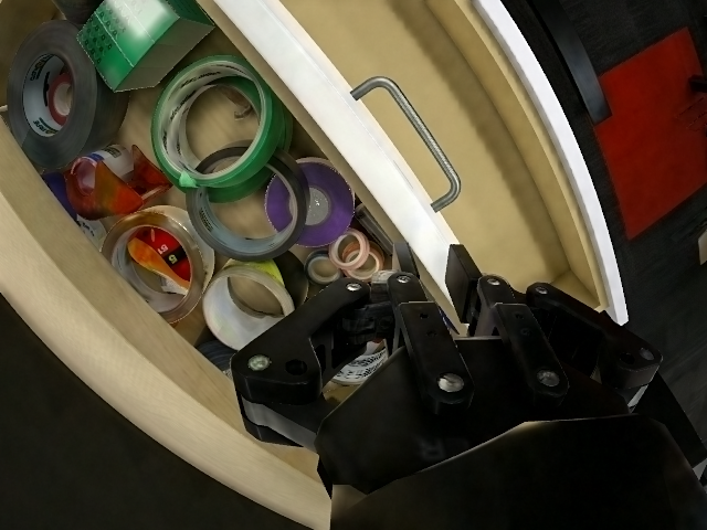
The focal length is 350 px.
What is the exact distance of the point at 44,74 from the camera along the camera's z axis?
0.212 m

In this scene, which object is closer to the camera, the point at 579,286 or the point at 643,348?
the point at 643,348

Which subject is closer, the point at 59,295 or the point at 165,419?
the point at 59,295

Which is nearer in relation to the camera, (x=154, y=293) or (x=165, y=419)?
(x=165, y=419)

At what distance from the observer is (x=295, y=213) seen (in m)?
0.254

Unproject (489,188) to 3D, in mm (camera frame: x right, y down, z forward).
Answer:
(177, -100, 429)

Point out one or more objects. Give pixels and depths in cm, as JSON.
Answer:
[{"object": "small pink tape roll", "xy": [335, 258], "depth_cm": 30.3}, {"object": "green package", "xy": [147, 45], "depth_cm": 18.0}, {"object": "dark grey tape roll", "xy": [288, 236], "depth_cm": 26.5}, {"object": "green tape roll", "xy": [246, 168], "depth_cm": 21.1}]

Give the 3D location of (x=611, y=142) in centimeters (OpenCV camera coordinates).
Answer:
(83.3, -39.4, 88.3)

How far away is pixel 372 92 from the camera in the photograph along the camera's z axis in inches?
14.98

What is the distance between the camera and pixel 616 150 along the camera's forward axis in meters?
0.892

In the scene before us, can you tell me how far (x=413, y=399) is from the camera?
77 millimetres

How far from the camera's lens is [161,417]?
219mm

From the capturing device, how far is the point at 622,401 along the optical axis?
2.76 inches

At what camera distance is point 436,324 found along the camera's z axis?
94mm

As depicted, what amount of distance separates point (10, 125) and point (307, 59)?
1.062ft

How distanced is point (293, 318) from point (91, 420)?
0.737ft

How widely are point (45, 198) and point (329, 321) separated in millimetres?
212

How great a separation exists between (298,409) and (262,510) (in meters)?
0.289
